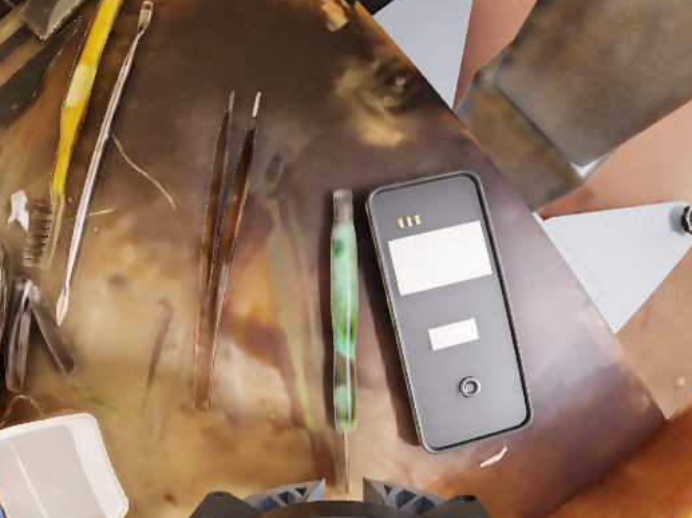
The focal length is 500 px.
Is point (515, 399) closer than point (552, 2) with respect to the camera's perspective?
Yes

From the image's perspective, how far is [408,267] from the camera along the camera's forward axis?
0.20 m

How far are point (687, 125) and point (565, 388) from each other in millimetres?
1116

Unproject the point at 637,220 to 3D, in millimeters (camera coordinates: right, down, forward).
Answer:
(596, -74, 911)

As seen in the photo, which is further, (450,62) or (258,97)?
(450,62)

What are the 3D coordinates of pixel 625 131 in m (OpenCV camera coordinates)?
(0.166, -0.074, 0.261)

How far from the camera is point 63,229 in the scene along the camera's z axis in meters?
0.22

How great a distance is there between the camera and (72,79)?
21.7cm

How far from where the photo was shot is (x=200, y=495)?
0.681ft

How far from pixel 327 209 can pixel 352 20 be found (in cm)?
9.6

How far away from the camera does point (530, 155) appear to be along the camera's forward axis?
360mm

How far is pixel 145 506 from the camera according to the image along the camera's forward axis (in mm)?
207

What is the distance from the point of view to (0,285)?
0.667 ft

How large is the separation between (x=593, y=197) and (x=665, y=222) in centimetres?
17.0

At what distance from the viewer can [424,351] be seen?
203 mm

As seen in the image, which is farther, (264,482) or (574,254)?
(574,254)

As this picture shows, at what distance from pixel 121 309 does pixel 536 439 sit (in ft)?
0.65
